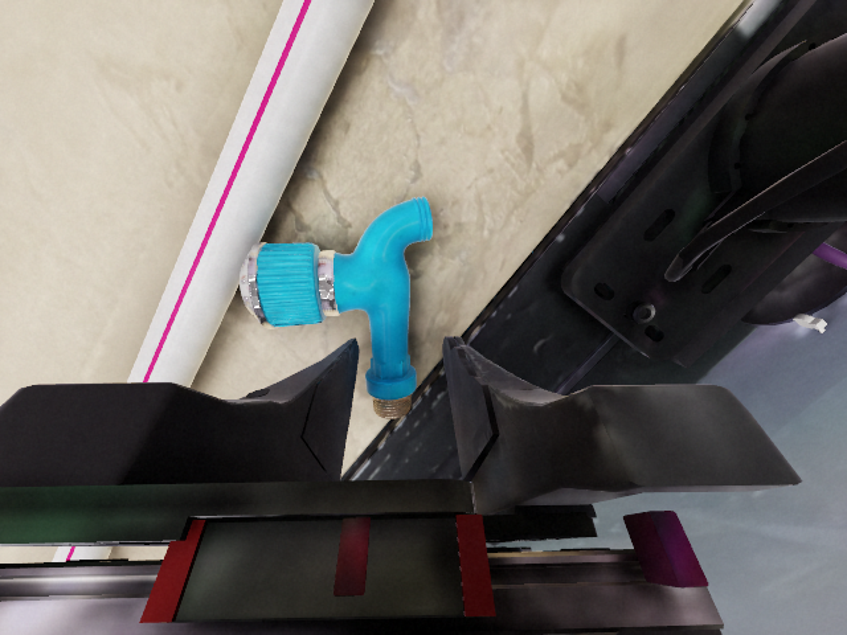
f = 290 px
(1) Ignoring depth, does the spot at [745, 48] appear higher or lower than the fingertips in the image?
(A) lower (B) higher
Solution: (B) higher
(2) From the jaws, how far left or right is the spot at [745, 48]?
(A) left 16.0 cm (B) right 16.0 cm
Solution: (B) right 16.0 cm
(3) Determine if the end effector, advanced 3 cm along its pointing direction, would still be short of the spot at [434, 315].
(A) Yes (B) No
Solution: (B) No
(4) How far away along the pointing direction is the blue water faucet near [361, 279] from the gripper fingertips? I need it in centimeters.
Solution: 0.7 cm
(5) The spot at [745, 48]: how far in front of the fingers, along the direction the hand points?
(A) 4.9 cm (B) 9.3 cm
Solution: (B) 9.3 cm
